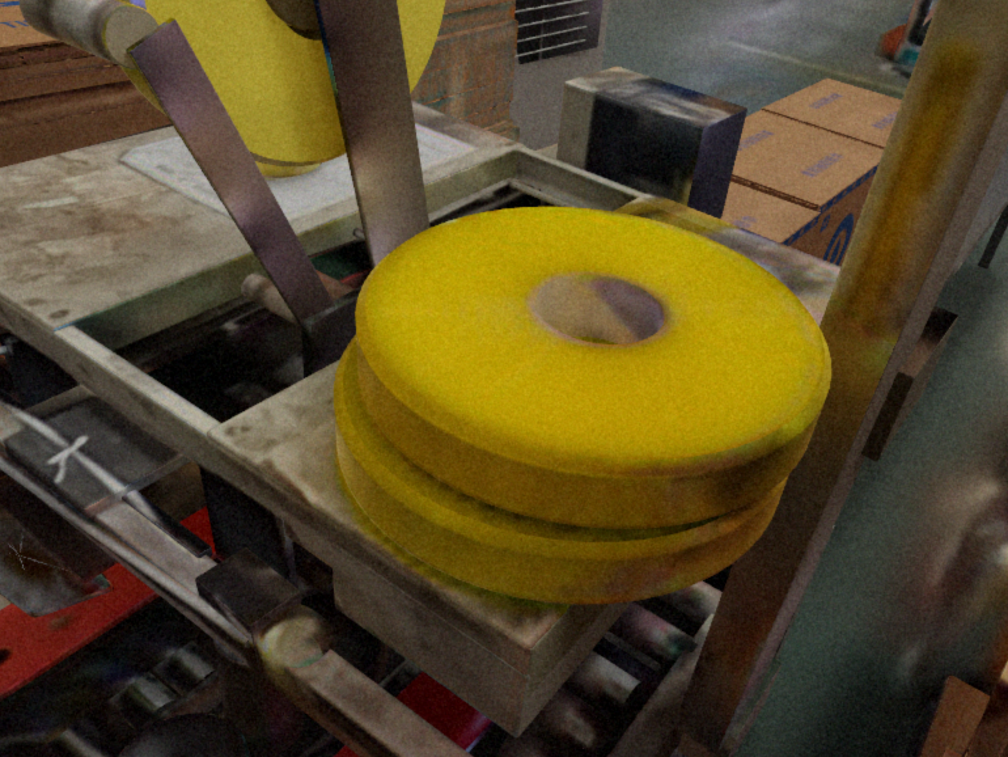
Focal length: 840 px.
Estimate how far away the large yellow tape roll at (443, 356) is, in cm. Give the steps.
Real size ≈ 26.2 cm
Opposite edges: (356, 329), (823, 407)
Size in pixels = √((823 − 356)² + (407 − 329)²) = 473 px
Depth = focal length × real size / size in pixels = 840 × 26.2 / 473 = 46.5 cm
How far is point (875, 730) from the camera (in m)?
1.52
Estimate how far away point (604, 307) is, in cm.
56.5
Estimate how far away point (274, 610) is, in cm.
47.4
